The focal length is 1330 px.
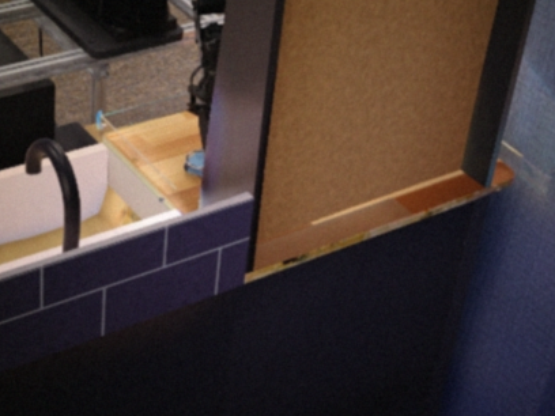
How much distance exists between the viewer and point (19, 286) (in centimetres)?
117.1

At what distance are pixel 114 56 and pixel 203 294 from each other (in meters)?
0.46

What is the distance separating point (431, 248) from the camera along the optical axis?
154.1cm

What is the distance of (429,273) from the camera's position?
156.7 centimetres

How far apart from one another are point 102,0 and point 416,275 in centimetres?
52.3

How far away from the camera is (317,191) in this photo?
1411 millimetres

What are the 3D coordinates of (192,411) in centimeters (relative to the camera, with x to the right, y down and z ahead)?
(-9.1, 21.9, 143.8)

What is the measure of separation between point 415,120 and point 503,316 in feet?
1.18

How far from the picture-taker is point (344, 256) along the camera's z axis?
144.9cm

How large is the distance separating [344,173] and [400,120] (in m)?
0.08

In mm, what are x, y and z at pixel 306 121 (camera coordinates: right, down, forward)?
(29, -87, 1340)

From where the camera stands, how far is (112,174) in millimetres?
1541

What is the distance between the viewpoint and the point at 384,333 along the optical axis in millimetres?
1580

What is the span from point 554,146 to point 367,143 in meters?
0.26

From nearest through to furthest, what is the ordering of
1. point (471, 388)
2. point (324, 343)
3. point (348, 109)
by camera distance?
point (348, 109) < point (324, 343) < point (471, 388)

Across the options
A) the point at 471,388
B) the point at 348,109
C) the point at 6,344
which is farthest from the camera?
the point at 471,388

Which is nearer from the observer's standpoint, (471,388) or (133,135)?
(133,135)

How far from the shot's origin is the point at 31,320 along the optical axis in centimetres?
120.3

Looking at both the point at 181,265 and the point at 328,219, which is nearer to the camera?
the point at 181,265

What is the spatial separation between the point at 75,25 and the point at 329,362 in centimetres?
54.3

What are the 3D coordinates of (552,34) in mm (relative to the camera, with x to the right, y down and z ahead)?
(314, -198, 1514)

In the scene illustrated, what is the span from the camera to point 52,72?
5.414 feet

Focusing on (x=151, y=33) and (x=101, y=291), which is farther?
(x=151, y=33)
